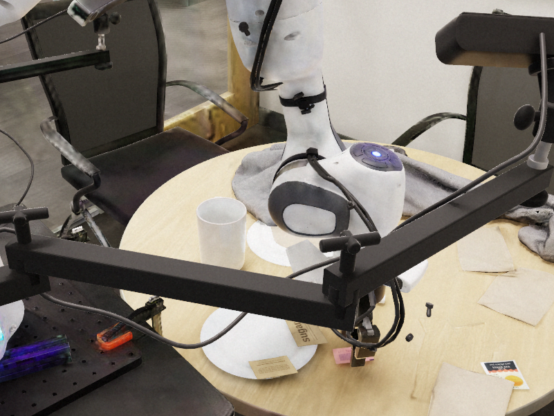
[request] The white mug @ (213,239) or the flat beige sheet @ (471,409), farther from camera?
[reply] the white mug
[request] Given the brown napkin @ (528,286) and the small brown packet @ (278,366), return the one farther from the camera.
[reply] the brown napkin
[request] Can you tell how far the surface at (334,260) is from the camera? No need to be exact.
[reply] around 59 cm
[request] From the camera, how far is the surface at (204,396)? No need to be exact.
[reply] around 79 cm
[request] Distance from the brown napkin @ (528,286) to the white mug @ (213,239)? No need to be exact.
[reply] around 58 cm
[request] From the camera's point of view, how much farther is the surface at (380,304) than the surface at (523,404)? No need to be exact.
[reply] around 18 cm
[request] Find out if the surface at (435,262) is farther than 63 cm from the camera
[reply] yes
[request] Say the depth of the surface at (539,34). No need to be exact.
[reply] around 53 cm
